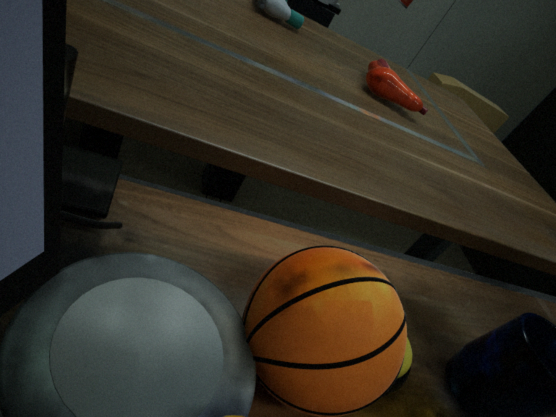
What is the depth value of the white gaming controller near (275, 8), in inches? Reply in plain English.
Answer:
Around 33.2 inches.
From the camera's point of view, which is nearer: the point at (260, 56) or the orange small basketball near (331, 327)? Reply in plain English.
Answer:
The nearer one is the orange small basketball near (331, 327).
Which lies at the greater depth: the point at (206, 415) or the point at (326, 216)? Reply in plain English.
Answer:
The point at (326, 216), by depth.
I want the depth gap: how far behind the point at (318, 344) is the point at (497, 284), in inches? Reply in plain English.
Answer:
14.6 inches behind.
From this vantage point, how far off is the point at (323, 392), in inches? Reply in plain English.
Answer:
The depth is 9.6 inches.
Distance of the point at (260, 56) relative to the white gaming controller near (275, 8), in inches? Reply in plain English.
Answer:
Best guess: 9.6 inches.
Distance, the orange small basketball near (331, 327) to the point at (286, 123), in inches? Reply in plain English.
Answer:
Somewhere around 13.6 inches.
